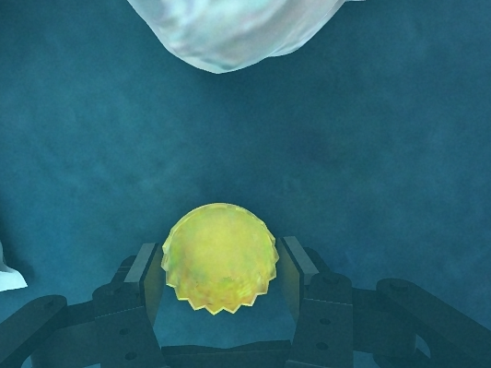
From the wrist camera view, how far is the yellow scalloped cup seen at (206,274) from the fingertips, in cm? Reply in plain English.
Distance from the claw tips to the yellow scalloped cup seen at (206,274) is estimated at 1.7 centimeters.
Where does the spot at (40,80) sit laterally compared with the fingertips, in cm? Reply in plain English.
For the fingers to line up with the spot at (40,80), the hand should shift 7.5 centimeters to the left.
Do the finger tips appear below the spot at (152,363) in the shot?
No.
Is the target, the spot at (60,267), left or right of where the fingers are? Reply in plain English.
Relative to the gripper, the spot at (60,267) is on the left.
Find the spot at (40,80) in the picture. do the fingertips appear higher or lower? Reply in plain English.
In the picture, the fingertips appear lower than the spot at (40,80).
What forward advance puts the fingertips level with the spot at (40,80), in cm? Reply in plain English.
Along the gripper's pointing direction, the spot at (40,80) lies ahead of the fingertips by 1.8 centimeters.
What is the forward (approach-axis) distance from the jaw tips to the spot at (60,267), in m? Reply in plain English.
Depth-wise, along the approach, the spot at (60,267) lies in front of the fingers by 0.019 meters.
